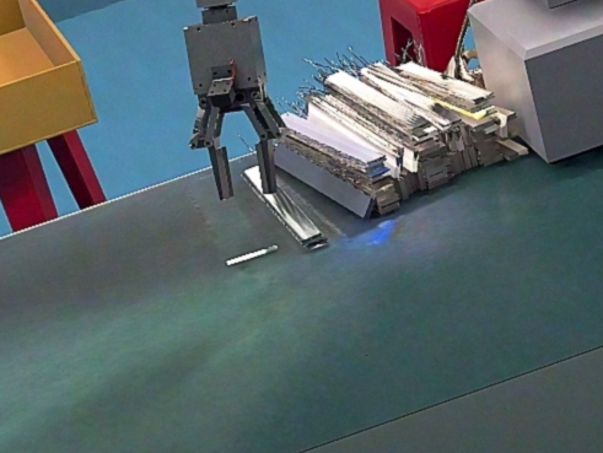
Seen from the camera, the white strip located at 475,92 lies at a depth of 14 feet.
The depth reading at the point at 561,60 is 14 feet.
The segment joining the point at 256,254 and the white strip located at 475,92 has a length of 1 foot.
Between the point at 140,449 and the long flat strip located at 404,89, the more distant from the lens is the long flat strip located at 404,89.
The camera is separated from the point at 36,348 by 14 feet.
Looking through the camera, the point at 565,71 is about 14 feet away.
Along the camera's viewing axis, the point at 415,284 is 14 feet out.
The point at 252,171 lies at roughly 15 feet from the camera.
